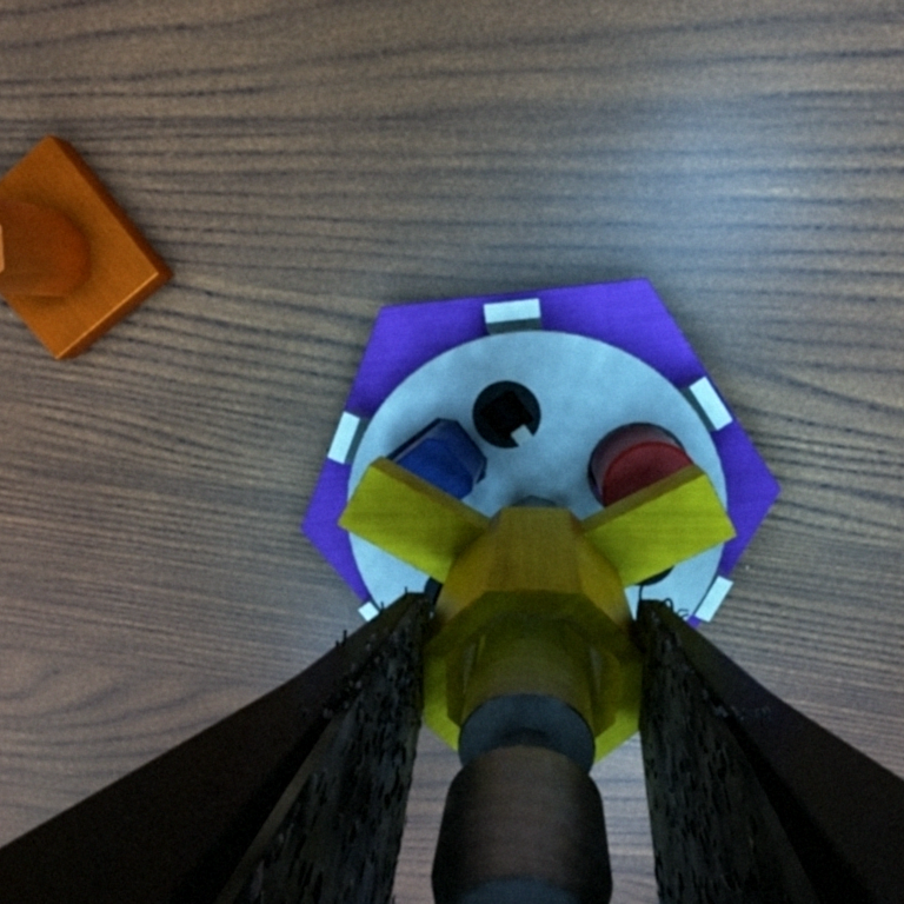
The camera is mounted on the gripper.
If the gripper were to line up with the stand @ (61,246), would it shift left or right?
Left.
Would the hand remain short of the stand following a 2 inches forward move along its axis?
Yes.
